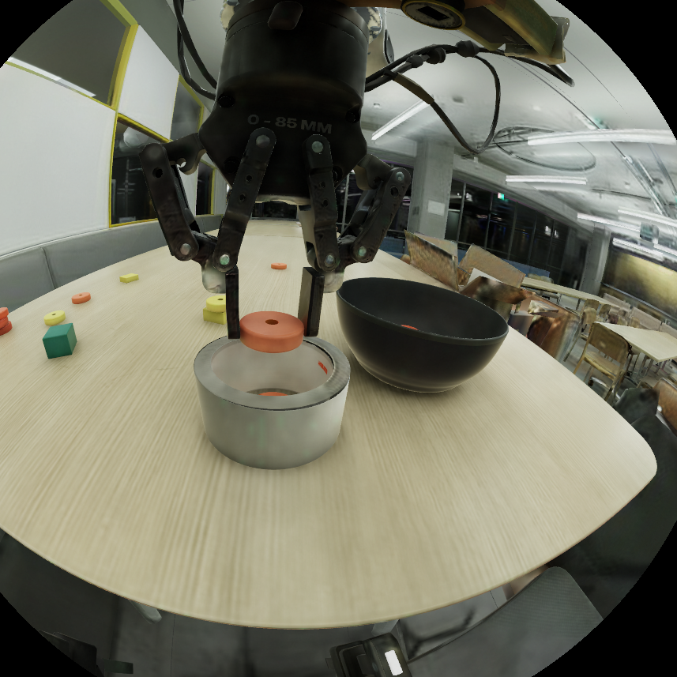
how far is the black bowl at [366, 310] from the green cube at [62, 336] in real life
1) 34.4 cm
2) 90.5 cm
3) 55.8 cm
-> 1
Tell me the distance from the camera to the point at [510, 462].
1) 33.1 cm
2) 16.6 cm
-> 2
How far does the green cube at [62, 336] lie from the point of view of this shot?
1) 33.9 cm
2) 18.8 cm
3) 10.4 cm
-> 2
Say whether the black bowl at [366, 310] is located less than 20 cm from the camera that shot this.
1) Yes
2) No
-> 2
